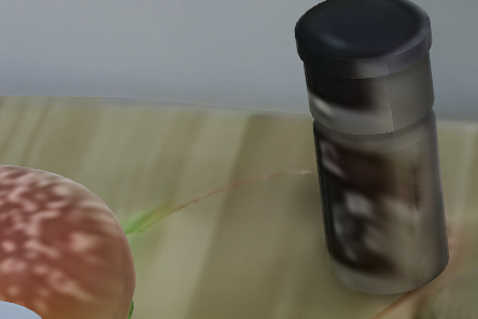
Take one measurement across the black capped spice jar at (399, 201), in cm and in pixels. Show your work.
Real size ~ 4.3 cm
Opposite edges: (322, 209), (443, 197)
Size in pixels = sqrt((443 - 322)**2 + (209 - 197)**2) = 122 px
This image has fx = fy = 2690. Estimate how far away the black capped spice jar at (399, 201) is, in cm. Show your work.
Distance from the camera = focal length * real size / size in pixels = 2690 * 4.3 / 122 = 94.8 cm
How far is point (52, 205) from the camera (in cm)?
86.4
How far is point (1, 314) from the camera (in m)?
0.62
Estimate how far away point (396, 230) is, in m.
0.93
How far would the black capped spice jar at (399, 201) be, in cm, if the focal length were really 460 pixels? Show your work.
Distance from the camera = focal length * real size / size in pixels = 460 * 4.3 / 122 = 16.2 cm
